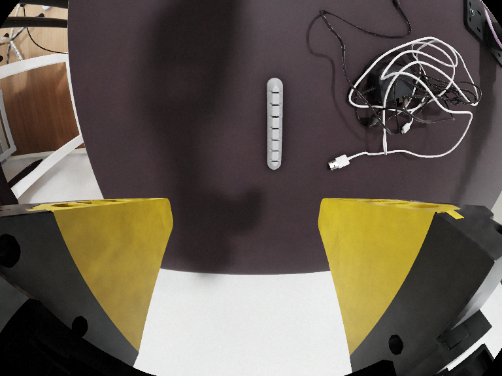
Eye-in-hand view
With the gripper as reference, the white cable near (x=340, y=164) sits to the right.
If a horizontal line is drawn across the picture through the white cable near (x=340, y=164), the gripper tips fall below it.
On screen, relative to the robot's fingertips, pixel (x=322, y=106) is higher.
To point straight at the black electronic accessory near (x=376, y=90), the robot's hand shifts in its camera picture up.
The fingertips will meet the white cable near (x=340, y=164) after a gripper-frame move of 13.1 cm right, 2.5 cm down and 18.8 cm forward.
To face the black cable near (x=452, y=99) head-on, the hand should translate 27.5 cm right and 9.6 cm up.
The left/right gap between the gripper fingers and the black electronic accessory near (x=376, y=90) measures 16.4 cm right.
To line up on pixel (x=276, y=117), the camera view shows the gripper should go up.
